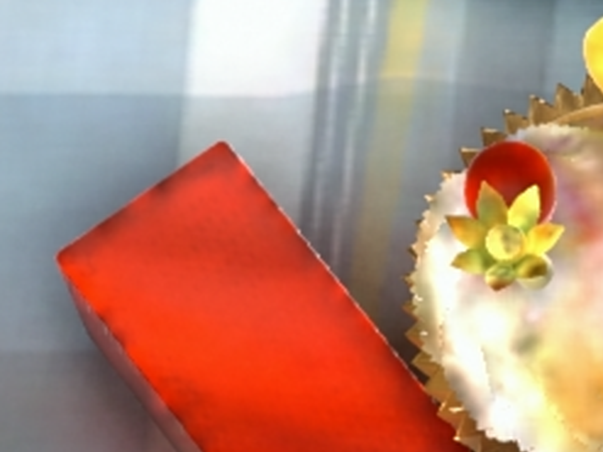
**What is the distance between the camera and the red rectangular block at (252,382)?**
21 inches

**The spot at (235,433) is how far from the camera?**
21 inches

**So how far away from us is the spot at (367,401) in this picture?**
21 inches

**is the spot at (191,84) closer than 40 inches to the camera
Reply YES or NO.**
YES

